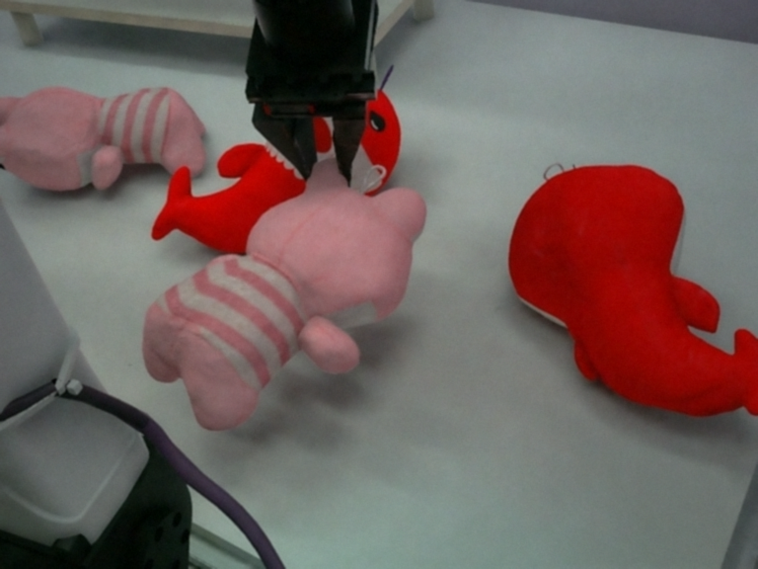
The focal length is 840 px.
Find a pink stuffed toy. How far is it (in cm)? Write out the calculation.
Location: (295, 273)
Endpoints: (186, 391), (419, 193)
Apparent size = √((419 − 186)² + (391 − 193)²) = 306 px
Actual size ≈ 18.9 cm
Depth = focal length × actual size ÷ apparent size = 840 × 18.9 ÷ 306 = 51.9 cm
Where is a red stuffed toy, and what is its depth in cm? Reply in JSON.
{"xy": [637, 315], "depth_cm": 50.6}
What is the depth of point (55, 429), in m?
0.31
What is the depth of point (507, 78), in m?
0.86
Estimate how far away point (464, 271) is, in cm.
65.7
